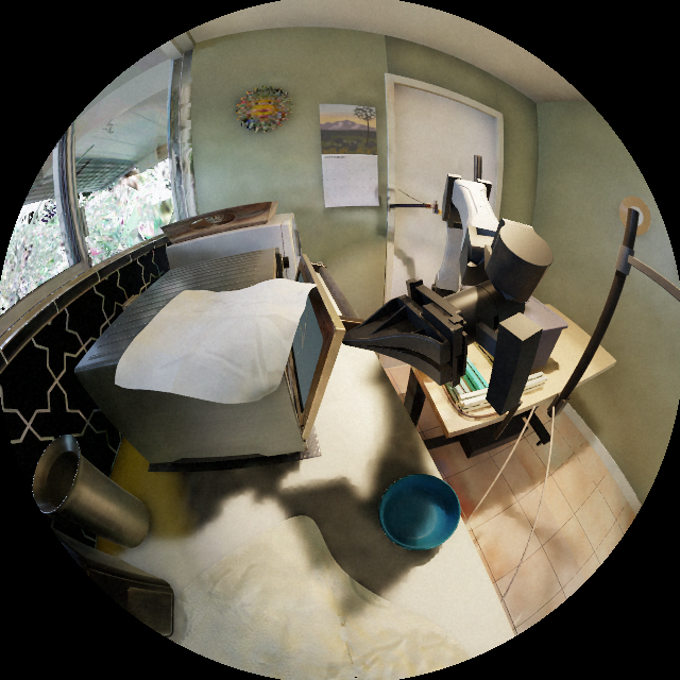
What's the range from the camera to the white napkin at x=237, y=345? 20.1 cm
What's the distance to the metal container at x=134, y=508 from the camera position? 20.5 cm
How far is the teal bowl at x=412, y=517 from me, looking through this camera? 26.6 cm
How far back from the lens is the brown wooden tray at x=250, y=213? 57.9 cm
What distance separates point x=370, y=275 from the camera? 142.4 cm
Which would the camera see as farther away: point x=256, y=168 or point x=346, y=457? point x=256, y=168
